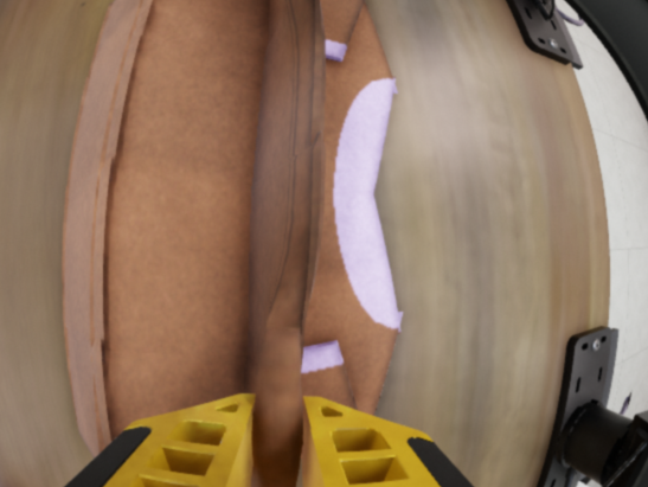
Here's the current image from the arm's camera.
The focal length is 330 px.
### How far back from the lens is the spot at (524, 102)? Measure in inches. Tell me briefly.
Somewhere near 9.1 inches.

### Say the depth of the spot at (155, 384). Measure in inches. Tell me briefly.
5.0 inches, roughly.

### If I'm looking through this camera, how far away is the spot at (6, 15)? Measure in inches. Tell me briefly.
Depth: 6.0 inches.

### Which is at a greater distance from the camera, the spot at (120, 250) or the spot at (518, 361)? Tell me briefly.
the spot at (518, 361)

